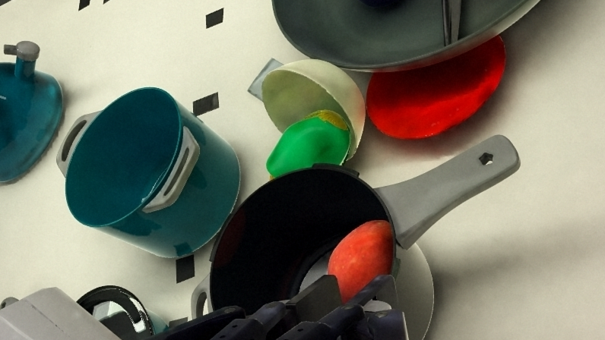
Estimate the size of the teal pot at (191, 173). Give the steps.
Actual span ≈ 10.8 cm
Edges: (100, 232), (196, 116)
Span in the image = √((196 − 100)² + (232 − 116)²) = 151 px
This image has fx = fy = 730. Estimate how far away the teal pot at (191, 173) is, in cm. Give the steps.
Distance from the camera = focal length × actual span / span in the image = 730 × 10.8 / 151 = 52.2 cm
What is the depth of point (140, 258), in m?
0.594
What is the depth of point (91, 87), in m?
0.746
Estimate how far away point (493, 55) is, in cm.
47.5
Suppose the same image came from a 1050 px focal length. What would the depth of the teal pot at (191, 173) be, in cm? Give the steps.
Distance from the camera = focal length × actual span / span in the image = 1050 × 10.8 / 151 = 75.1 cm
